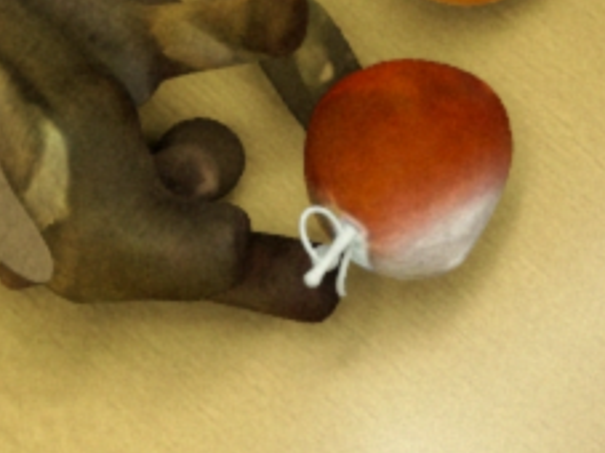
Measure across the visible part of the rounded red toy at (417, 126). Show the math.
Actual size: about 7.1 cm
Edges: (304, 150), (505, 108)
Size in the image = sqrt((505 - 304)^2 + (150 - 108)^2) = 205 px
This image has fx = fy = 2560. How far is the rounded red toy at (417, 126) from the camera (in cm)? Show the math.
Depth = focal length * actual size / size in the image = 2560 * 7.1 / 205 = 88.7 cm
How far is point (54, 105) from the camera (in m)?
0.854
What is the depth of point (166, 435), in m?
0.904
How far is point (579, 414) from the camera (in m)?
0.893
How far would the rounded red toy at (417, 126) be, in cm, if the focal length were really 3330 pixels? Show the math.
Depth = focal length * actual size / size in the image = 3330 * 7.1 / 205 = 115.3 cm
